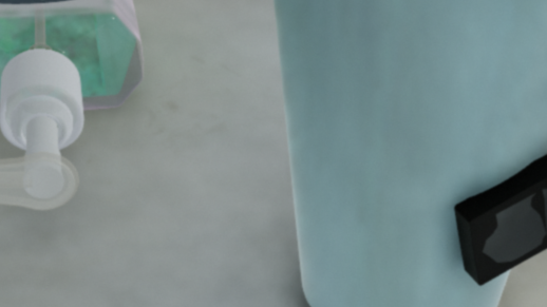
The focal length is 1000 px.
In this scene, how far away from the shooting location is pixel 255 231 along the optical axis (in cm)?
31.4

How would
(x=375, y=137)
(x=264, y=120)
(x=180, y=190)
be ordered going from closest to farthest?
(x=375, y=137) → (x=180, y=190) → (x=264, y=120)

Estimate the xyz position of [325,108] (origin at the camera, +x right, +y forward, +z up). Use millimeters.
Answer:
(12, 227, 10)

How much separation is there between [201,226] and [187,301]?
37 mm

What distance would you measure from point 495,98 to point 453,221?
0.035 m

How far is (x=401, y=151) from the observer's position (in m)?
0.222

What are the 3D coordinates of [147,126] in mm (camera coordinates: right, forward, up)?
(-46, 369, 10)

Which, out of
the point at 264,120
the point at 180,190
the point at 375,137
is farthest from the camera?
the point at 264,120

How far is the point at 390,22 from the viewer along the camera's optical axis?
20.4 cm

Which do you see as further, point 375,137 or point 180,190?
point 180,190

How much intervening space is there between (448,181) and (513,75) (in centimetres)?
3.0

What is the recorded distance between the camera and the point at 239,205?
326 millimetres

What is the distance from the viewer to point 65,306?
0.281m

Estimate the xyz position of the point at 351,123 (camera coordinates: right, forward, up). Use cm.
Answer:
(1.7, 22.4, 0.7)

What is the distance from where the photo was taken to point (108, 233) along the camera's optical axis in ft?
1.019

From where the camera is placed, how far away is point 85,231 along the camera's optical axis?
0.311 m

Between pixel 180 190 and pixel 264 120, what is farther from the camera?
pixel 264 120

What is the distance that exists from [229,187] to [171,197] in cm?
2.0

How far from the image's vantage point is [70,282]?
29.0cm

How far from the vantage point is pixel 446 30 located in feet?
0.660
